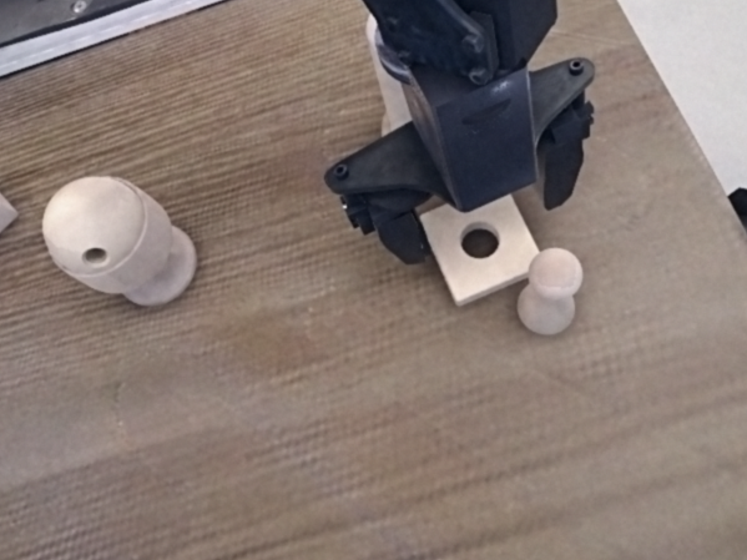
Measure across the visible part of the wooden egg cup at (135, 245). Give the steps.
True span ~ 4.5 cm
Edge pixels: (101, 291), (163, 209)
Span in pixels = sqrt((163 - 101)**2 + (291 - 209)**2) = 103 px
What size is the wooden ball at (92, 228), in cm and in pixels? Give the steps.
True span ~ 4.0 cm
Edge pixels: (92, 177), (92, 272)
Span in pixels = 272 - 177 = 95 px
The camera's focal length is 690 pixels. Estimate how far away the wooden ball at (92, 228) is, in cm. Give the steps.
Distance from the camera = focal length * true span / span in pixels = 690 * 4.0 / 95 = 29.1 cm
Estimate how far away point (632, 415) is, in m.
0.29
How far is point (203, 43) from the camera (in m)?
0.39
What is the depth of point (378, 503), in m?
0.29
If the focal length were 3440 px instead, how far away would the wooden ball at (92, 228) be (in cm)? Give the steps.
Distance from the camera = focal length * true span / span in pixels = 3440 * 4.0 / 95 = 144.8 cm
